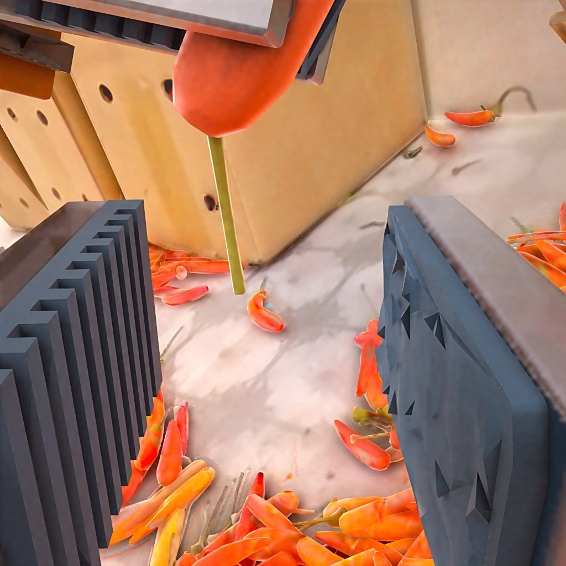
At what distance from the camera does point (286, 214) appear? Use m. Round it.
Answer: 0.50 m
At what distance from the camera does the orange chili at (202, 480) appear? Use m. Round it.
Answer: 0.32 m
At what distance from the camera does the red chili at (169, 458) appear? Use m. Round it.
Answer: 0.33 m
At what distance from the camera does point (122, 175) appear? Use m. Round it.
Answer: 0.54 m
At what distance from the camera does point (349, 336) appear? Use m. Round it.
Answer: 0.39 m
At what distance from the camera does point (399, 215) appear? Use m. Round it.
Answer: 0.07 m
